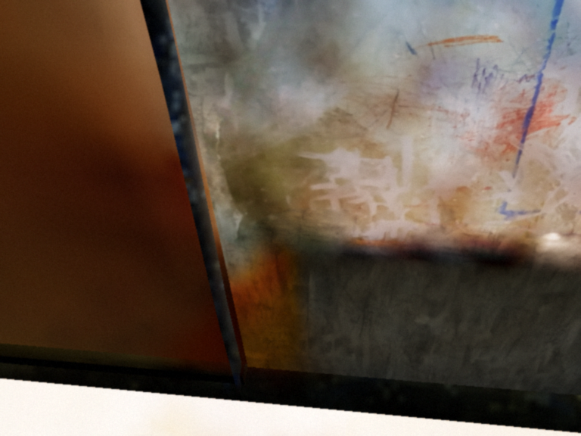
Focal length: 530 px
pixel (324, 179) observed depth - 1.12 metres.
direct distance pixel (557, 274)–pixel (298, 133) - 0.71 metres.
distant one of pixel (343, 350), pixel (472, 271) - Pixel (343, 350).
pixel (149, 367) depth value - 1.72 metres.
true distance pixel (343, 350) to pixel (358, 371) - 0.13 metres.
measured depth of pixel (298, 133) - 1.04 metres.
Distance (pixel (324, 179), pixel (149, 367)) - 0.98 metres.
closer to viewer pixel (358, 371) vs pixel (557, 274) - Pixel (557, 274).
